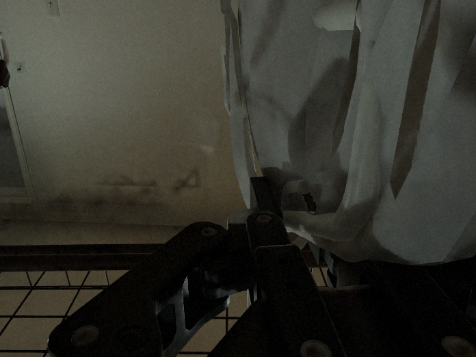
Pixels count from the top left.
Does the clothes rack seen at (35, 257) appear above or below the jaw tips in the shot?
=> below
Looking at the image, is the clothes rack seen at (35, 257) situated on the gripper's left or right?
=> left
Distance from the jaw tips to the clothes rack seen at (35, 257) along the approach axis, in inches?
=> 7.0 inches
